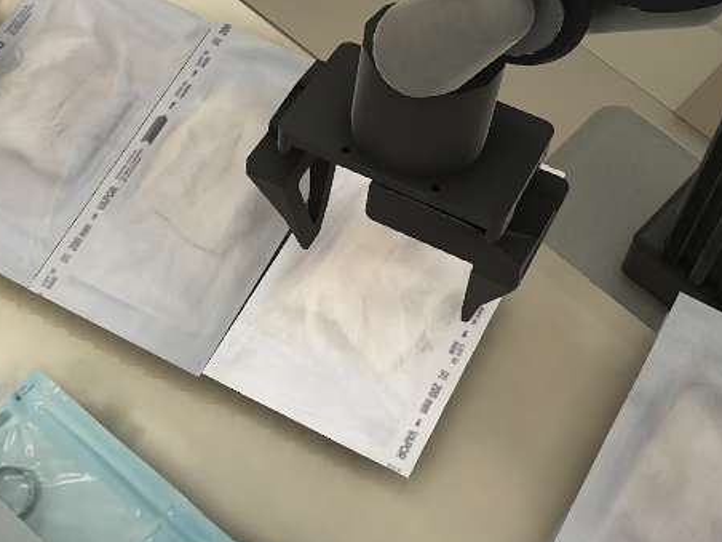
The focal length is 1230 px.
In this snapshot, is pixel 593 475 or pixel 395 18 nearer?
pixel 395 18

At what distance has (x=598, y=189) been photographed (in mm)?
1411

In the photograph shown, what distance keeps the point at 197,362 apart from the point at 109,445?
5.6 centimetres

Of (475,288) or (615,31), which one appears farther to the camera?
(475,288)

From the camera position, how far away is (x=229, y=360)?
1.917ft

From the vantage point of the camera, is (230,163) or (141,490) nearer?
(141,490)

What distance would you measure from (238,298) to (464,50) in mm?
221

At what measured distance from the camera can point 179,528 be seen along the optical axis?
551 mm

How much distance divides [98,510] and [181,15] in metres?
0.275

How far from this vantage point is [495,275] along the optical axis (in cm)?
50.4

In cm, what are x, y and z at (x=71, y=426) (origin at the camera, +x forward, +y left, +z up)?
(58.1, 13.7, -7.3)

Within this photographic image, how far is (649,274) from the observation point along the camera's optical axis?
131.9 centimetres

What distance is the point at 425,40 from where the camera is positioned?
431 millimetres

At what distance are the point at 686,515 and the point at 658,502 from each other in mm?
12

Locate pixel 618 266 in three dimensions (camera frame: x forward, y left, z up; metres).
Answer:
(1.370, -0.286, 0.005)

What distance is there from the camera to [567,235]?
138.7cm

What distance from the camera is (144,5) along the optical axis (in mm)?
674
